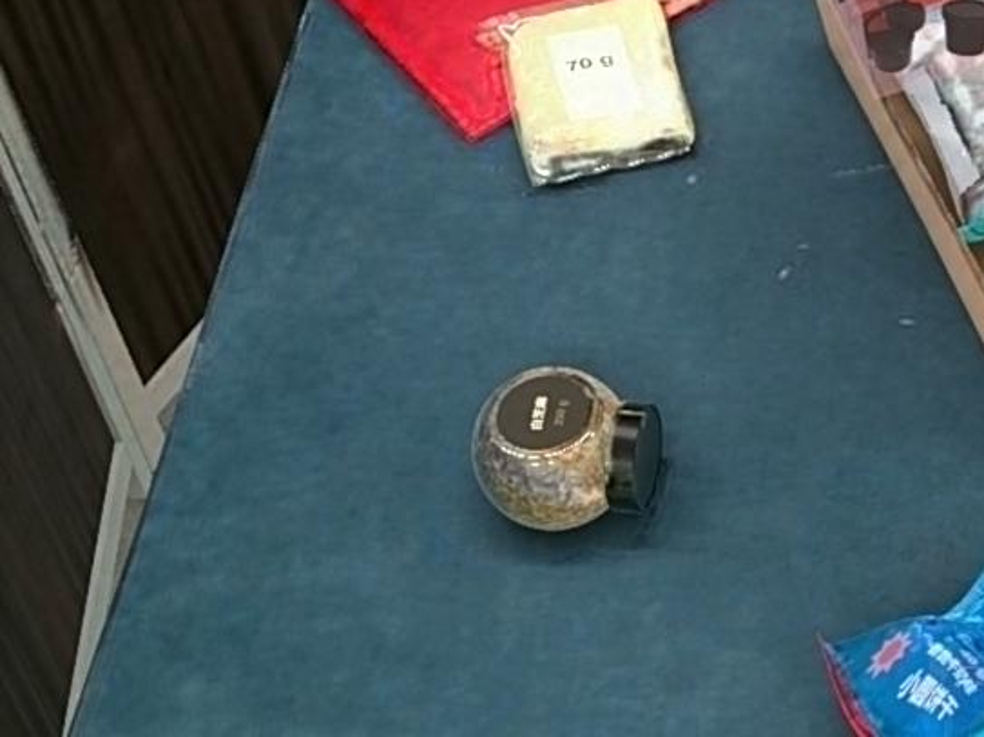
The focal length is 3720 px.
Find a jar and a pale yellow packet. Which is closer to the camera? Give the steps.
Jar: pixel (522, 431), depth ≈ 222.6 cm
Pale yellow packet: pixel (573, 86), depth ≈ 246.8 cm
Depths: 222.6 < 246.8
Closer to the camera: jar
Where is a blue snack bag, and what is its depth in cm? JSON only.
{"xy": [916, 685], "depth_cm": 207.3}
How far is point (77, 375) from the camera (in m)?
3.135
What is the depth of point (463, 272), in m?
2.415
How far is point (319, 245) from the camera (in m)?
2.452
